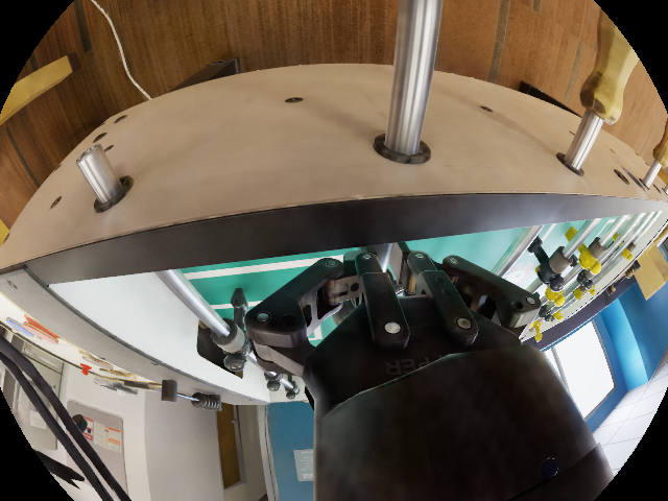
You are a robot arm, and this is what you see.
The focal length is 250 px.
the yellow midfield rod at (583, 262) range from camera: 0.292 m
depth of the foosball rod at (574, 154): 0.108 m
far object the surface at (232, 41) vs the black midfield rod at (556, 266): The surface at (232, 41)
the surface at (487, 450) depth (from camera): 0.024 m
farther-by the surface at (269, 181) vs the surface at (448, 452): 0.063 m
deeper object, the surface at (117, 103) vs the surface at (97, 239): The surface at (117, 103)
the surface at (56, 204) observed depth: 0.095 m
